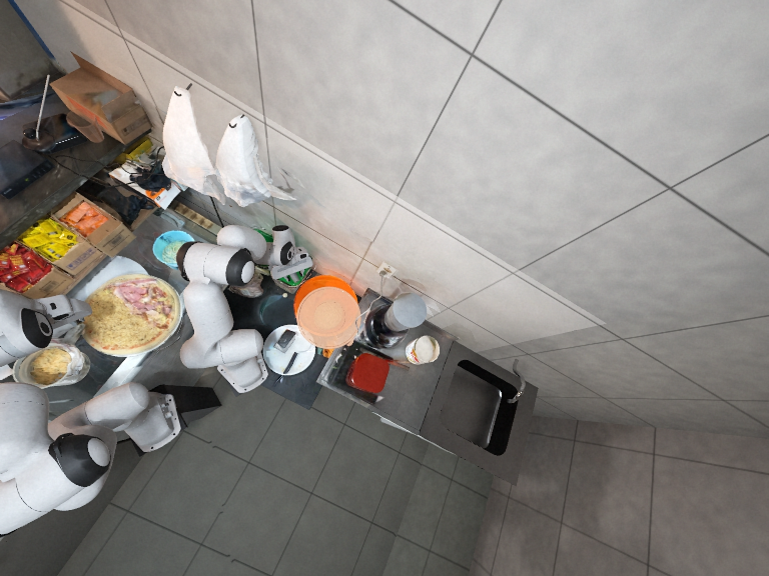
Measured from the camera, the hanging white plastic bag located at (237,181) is 3.4ft away.
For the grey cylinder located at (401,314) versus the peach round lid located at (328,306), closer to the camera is the grey cylinder.
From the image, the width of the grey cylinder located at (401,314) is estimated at 0.5ft.
